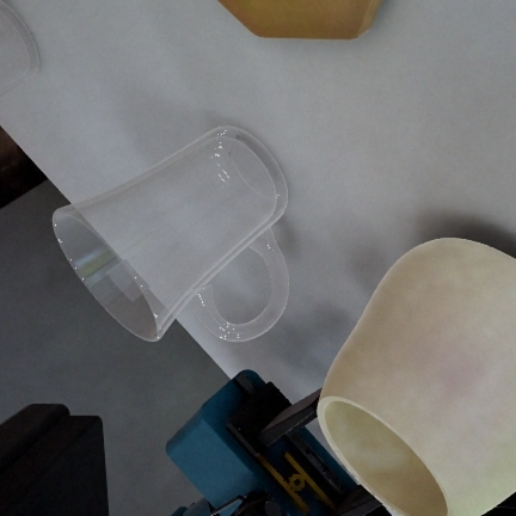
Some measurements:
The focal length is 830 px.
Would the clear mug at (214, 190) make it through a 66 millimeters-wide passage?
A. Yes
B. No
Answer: B.
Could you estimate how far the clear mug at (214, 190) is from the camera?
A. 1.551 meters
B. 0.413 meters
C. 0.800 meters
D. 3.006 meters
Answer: B.
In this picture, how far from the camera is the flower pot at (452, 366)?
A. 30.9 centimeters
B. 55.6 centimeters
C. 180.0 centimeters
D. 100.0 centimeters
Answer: A.
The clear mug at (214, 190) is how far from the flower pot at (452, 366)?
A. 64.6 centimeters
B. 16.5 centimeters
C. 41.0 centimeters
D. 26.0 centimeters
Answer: B.
